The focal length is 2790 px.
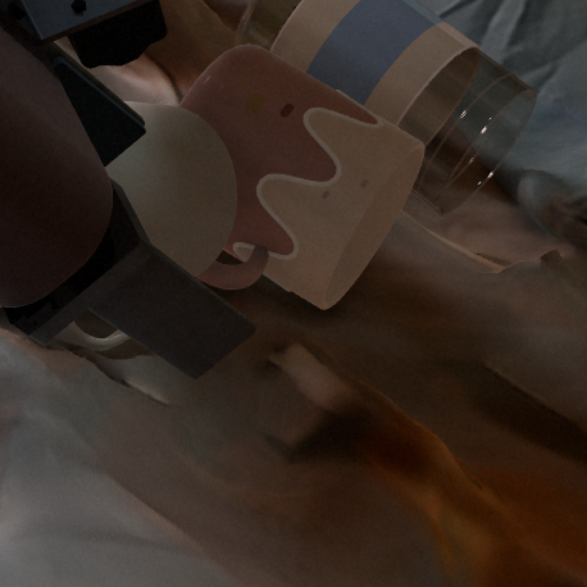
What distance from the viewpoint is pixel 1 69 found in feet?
2.16

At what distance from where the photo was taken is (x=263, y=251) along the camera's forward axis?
1154 mm

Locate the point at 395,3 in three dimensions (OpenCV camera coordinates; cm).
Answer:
(4.8, -13.7, 131.4)

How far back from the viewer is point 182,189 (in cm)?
107.8

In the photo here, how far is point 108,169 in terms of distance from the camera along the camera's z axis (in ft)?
3.41

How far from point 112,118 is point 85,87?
0.053 feet

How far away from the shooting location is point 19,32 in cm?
69.3

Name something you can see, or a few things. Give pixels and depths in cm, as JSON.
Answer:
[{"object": "pink mug", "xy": [278, 139], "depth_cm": 114.5}]

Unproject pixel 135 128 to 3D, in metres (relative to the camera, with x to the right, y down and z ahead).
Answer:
(-0.046, -0.048, 0.806)

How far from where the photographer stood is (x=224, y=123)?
114.8 cm

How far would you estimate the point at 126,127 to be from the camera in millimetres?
804

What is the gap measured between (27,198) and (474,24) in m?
0.81

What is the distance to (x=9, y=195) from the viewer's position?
64.7cm

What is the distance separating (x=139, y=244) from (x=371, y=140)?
0.48m
